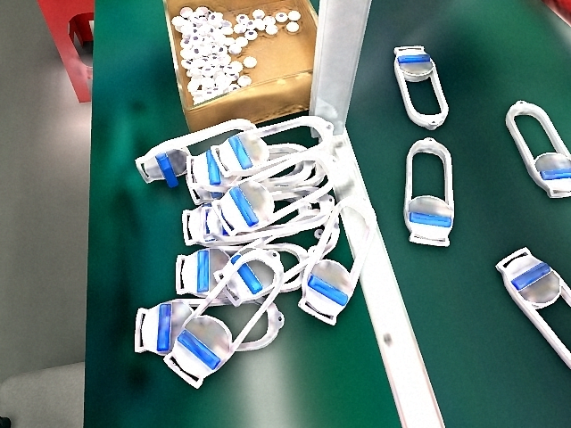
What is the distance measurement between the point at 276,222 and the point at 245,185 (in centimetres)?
6.5

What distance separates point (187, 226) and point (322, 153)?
0.594 feet

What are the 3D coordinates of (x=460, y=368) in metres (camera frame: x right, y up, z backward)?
(0.178, -0.157, -0.422)

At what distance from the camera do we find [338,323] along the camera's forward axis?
1.452 ft

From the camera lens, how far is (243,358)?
42.5 cm

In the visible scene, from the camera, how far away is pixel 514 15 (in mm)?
682

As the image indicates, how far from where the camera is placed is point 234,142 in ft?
1.58

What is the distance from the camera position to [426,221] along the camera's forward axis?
48.3cm

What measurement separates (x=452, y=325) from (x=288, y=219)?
0.21 metres

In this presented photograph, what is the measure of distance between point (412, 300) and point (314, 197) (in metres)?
0.16

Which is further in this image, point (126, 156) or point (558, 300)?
point (126, 156)

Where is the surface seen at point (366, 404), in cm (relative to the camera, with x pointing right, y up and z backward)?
(7.9, -18.6, -40.6)

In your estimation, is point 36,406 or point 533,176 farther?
point 36,406

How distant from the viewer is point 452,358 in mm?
426

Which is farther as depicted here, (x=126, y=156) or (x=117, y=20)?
(x=117, y=20)

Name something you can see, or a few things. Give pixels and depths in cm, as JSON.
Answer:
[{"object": "buckle", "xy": [209, 349], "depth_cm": 40.5}]

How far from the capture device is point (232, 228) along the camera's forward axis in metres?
0.46

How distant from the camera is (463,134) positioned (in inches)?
22.22
